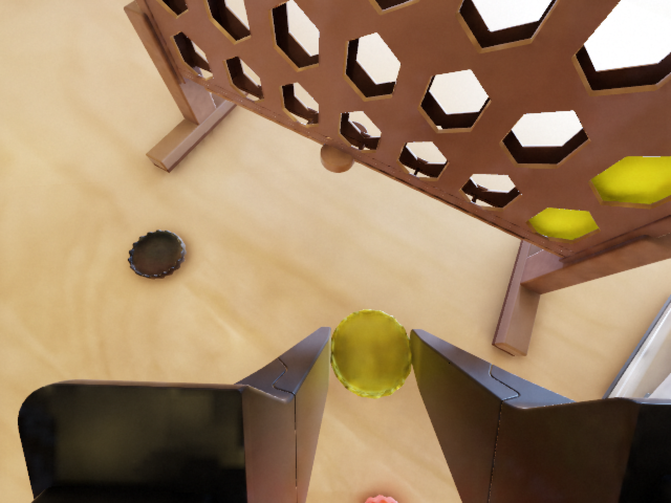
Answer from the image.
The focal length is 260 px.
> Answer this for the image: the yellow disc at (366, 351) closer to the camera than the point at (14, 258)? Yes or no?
Yes.
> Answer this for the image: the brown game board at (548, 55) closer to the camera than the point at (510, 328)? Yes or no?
Yes.
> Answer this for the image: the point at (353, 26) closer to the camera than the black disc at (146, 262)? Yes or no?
Yes.
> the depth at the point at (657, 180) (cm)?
Maybe 9.2 cm.
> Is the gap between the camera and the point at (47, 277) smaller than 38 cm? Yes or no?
Yes.
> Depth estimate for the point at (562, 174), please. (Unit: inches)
3.9 in, roughly.
